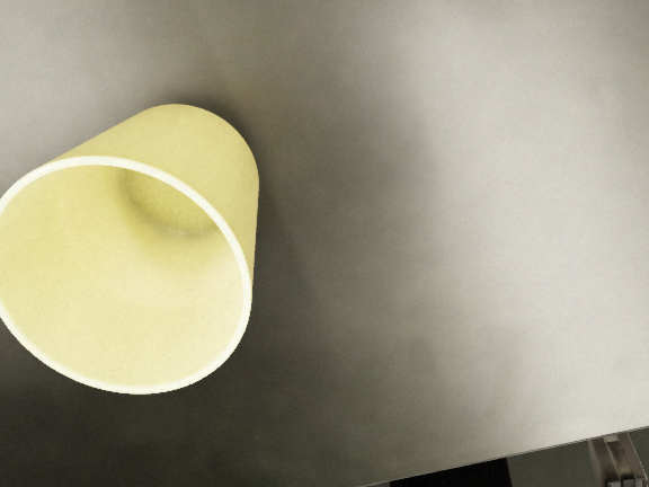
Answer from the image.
Who's farther from the camera here, the surface at x=449, y=451 or the surface at x=389, y=23?

surface at x=449, y=451

Taking depth into account, what's the distance between the yellow cup at pixel x=123, y=259 and the surface at x=449, y=451 (cm)? Round it. Leave out the unit.

17

Find the depth of the yellow cup at pixel x=123, y=259. In cm, please. Round it. Leave out the unit.

27

Tell me the distance from the camera to the surface at x=249, y=448. In cm, please. Round it. Leave out the unit.

35

